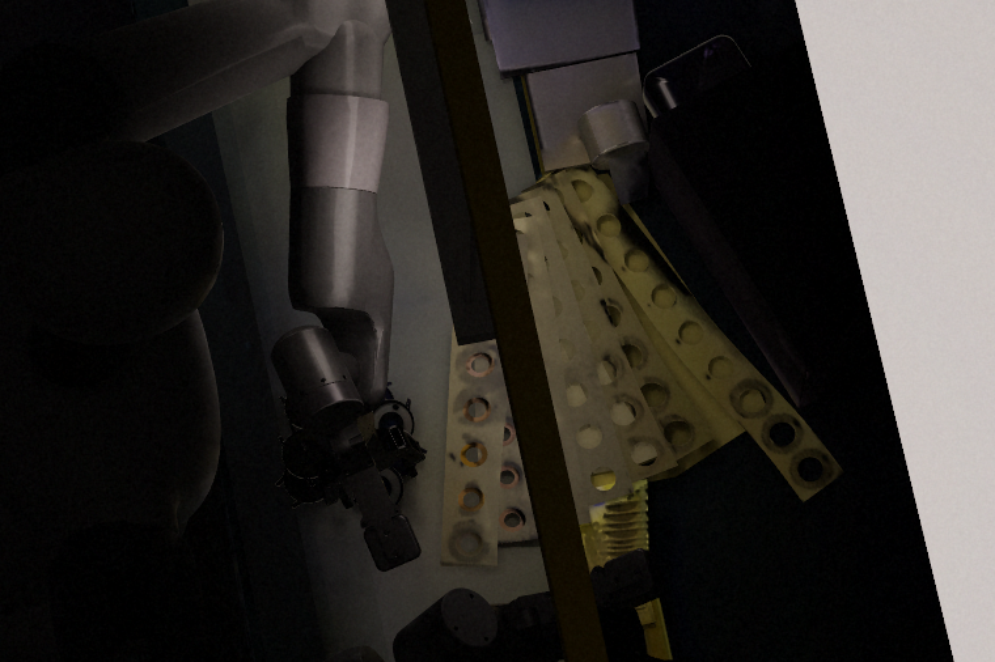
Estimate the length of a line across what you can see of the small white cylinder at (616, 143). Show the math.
Physical span ≈ 10.1 cm
Opposite edges: (602, 103), (637, 199)
Span in the image = √((637 - 602)² + (199 - 103)²) = 102 px
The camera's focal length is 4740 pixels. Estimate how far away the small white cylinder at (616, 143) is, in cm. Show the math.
Distance = focal length × physical span / span in the image = 4740 × 10.1 / 102 = 469.4 cm
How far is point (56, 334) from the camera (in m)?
3.794
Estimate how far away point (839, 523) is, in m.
4.499
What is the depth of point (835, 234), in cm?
445.7
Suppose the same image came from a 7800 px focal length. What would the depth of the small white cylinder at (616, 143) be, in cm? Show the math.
Distance = focal length × physical span / span in the image = 7800 × 10.1 / 102 = 772.4 cm
